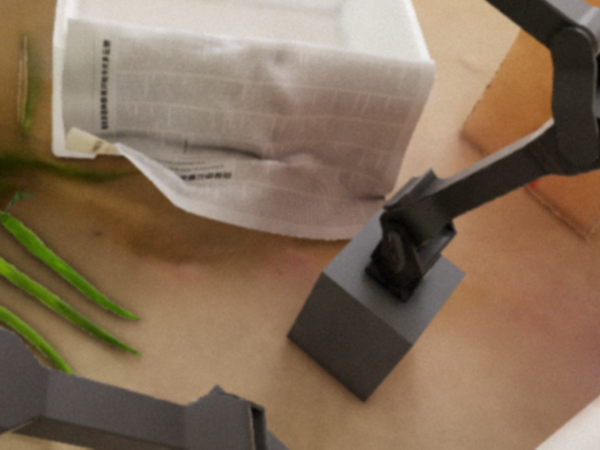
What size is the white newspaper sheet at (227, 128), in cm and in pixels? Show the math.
True span ≈ 52.9 cm
Edge pixels: (62, 105), (405, 154)
Span in pixels = √((405 - 62)² + (154 - 105)²) = 346 px
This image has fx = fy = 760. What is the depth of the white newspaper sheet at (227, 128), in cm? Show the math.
Depth = focal length · true span / span in pixels = 760 · 52.9 / 346 = 116.2 cm
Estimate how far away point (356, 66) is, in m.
1.09
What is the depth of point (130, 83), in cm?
102.5
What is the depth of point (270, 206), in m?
1.11
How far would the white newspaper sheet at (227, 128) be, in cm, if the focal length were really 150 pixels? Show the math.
Depth = focal length · true span / span in pixels = 150 · 52.9 / 346 = 22.9 cm
